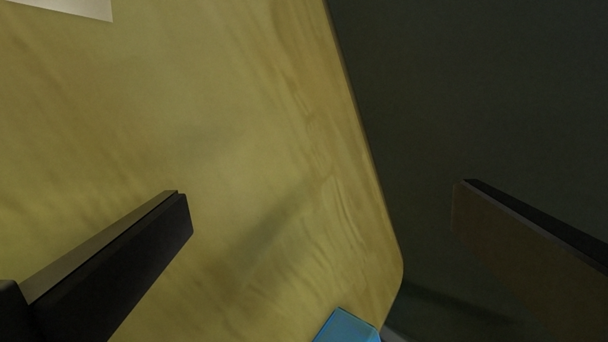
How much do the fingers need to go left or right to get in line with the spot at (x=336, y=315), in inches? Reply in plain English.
To line the gripper up with the spot at (x=336, y=315), it needs to move 0.9 inches right.

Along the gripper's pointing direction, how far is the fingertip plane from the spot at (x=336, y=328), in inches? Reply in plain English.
The gripper's remaining advance to be level with the spot at (x=336, y=328) is 3.4 inches.

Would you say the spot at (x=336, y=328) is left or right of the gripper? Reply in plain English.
The spot at (x=336, y=328) is positioned to the gripper's right.

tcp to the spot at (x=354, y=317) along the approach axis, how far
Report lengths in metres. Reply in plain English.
The forward offset of the spot at (x=354, y=317) from the gripper's fingertips along the gripper's axis is 0.093 metres.

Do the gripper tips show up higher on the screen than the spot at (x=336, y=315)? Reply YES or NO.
YES.

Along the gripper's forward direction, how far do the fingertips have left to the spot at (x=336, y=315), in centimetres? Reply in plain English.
Along where the gripper points, the separation between its tips and the spot at (x=336, y=315) is 9.8 centimetres.

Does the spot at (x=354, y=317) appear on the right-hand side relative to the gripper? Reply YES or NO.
YES

